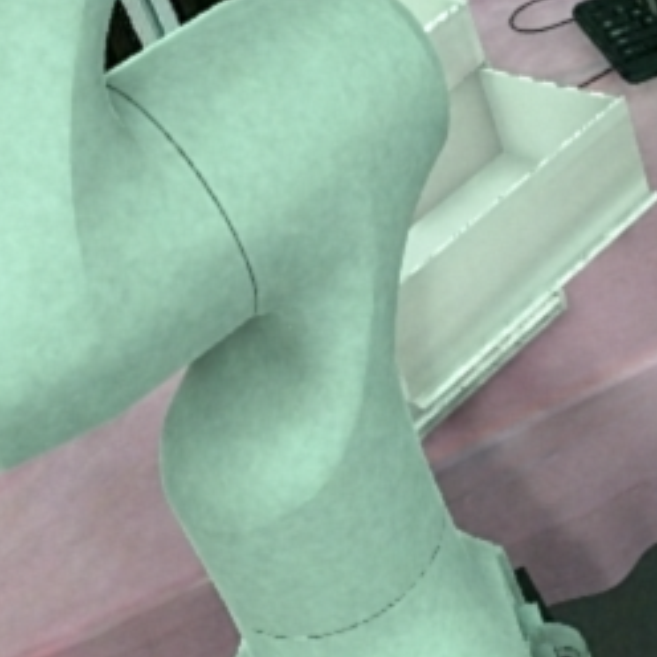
The scene depth at the point at (438, 168) is 856 mm.
The point at (425, 9) has a depth from the camera of 861 mm.
The point at (430, 226) is more remote from the camera than the point at (120, 255) by 380 mm.
Looking at the point at (152, 279) and the point at (621, 226), the one further back is the point at (621, 226).
The point at (425, 589) has a depth from the camera of 613 mm.
The estimated distance from the point at (120, 255) to the point at (621, 226) is 394 mm.
